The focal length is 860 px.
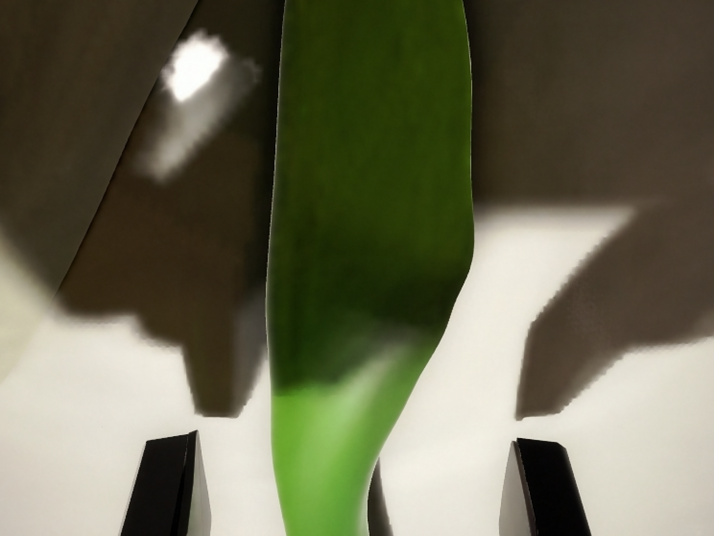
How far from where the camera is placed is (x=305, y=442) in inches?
4.66

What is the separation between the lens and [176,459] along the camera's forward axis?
114mm

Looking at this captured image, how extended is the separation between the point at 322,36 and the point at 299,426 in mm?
54

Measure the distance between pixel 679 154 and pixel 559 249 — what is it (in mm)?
19

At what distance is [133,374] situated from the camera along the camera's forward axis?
130 mm

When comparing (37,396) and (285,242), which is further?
(37,396)

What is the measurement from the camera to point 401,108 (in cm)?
8.9

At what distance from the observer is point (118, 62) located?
0.10 meters

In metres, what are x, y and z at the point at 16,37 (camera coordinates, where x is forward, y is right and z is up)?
(0.091, -0.036, 0.024)

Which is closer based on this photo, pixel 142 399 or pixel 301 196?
pixel 301 196

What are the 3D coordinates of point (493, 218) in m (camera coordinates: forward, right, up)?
(0.111, 0.017, 0.006)

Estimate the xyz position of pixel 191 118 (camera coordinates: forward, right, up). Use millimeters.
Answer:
(101, -19, 17)

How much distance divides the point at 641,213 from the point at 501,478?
57 millimetres

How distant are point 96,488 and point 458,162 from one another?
0.308 ft

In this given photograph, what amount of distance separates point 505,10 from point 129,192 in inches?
1.99

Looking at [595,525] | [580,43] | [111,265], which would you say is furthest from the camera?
[595,525]

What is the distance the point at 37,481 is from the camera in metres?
0.15

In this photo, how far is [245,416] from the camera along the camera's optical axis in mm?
136

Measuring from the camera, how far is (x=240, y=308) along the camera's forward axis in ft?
0.40

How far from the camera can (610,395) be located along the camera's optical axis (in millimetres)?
133

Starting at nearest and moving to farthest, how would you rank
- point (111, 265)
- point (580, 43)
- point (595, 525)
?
1. point (580, 43)
2. point (111, 265)
3. point (595, 525)

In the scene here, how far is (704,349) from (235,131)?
7.5cm

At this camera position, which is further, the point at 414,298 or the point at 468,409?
the point at 468,409
